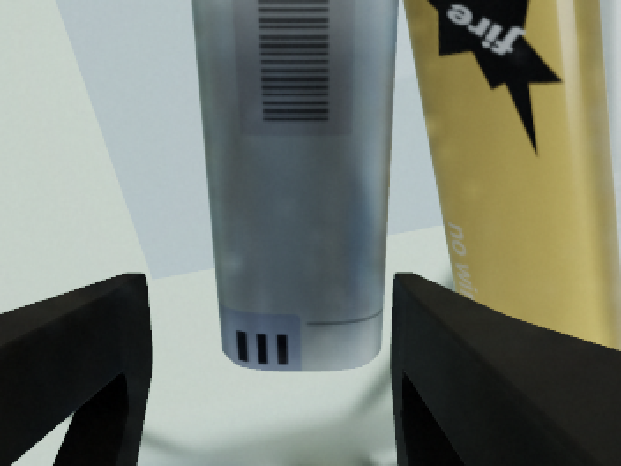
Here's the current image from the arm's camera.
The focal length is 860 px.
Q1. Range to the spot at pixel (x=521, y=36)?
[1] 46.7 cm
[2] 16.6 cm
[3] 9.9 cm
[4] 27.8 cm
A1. 3

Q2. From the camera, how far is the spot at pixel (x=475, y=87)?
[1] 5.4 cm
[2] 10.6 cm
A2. 2

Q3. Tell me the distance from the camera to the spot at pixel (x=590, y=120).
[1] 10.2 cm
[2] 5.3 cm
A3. 1

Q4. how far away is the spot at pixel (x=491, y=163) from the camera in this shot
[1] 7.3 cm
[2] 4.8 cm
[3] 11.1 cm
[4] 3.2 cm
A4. 3

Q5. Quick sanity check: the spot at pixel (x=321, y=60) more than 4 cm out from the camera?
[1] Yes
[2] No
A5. 1

